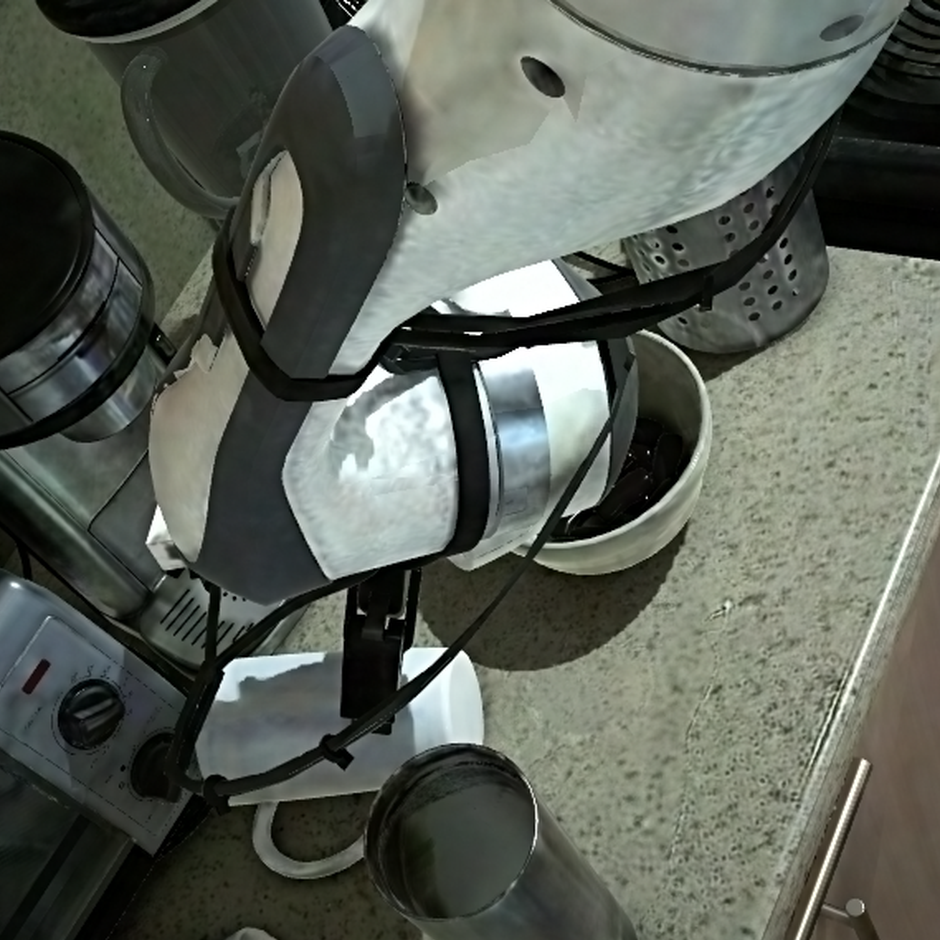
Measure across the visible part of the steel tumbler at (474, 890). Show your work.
Physical span ≈ 7.8 cm
Edges: (422, 929), (563, 826)
Span in the image = √((563 - 422)² + (929 - 826)²) = 175 px
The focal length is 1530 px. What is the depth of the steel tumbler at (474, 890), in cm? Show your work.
Distance = focal length × physical span / span in the image = 1530 × 7.8 / 175 = 68.2 cm
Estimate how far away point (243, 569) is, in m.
0.528
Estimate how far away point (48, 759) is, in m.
0.814
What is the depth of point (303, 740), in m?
0.845
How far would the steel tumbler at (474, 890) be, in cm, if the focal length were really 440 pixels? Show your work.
Distance = focal length × physical span / span in the image = 440 × 7.8 / 175 = 19.6 cm
